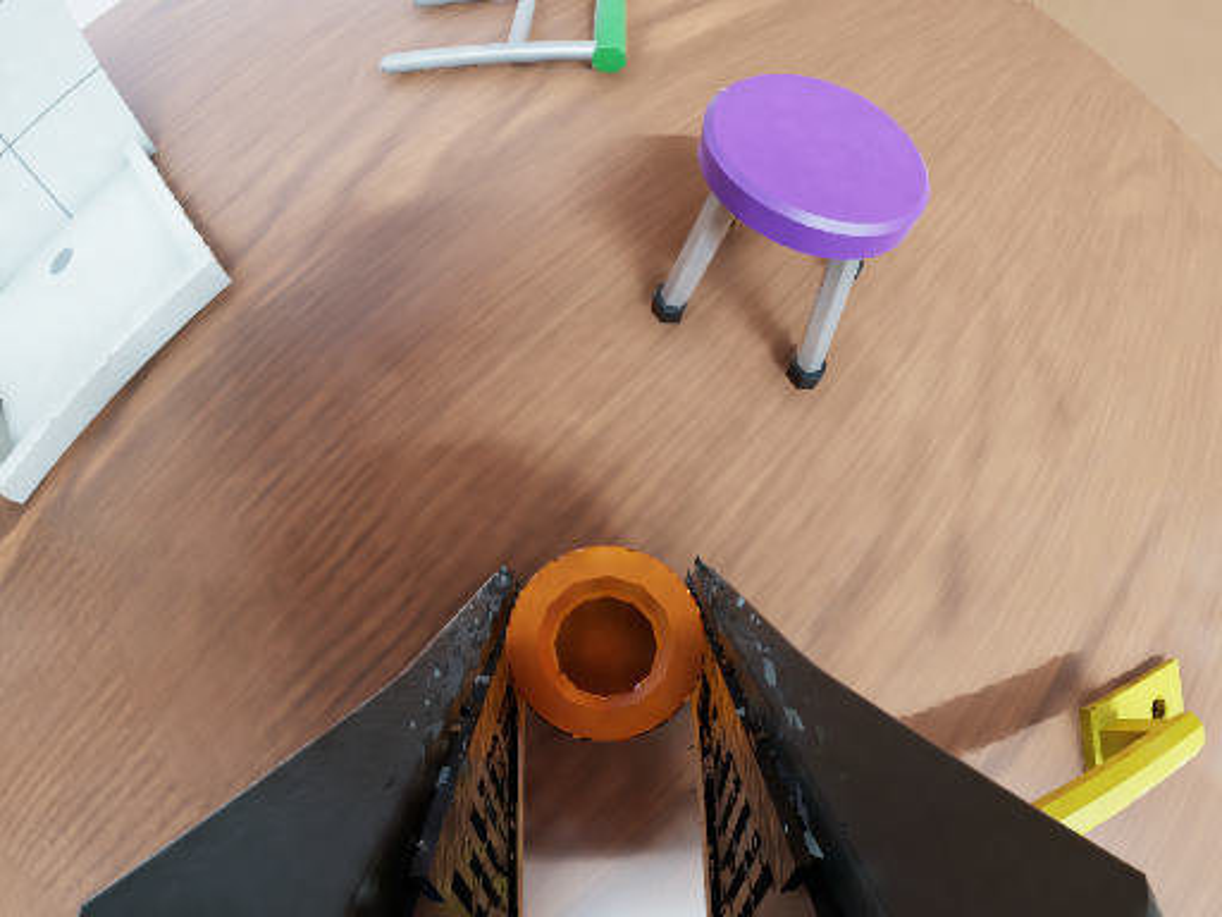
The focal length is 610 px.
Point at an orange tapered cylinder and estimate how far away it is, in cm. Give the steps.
Position in the image: (624, 667)
Edges: (505, 644), (705, 644)
Apparent span = 705 − 505 = 200 px
Actual span ≈ 2.5 cm
Distance from the camera = focal length × actual span ÷ apparent span = 610 × 2.5 ÷ 200 = 7.6 cm
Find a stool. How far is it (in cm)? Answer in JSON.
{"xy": [779, 175], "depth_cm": 9.5}
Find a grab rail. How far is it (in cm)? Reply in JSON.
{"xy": [1120, 758], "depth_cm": 8.4}
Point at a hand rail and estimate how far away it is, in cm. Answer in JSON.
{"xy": [612, 46], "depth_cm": 16.6}
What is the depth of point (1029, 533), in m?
0.130
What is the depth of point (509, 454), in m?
0.132
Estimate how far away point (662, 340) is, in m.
0.143
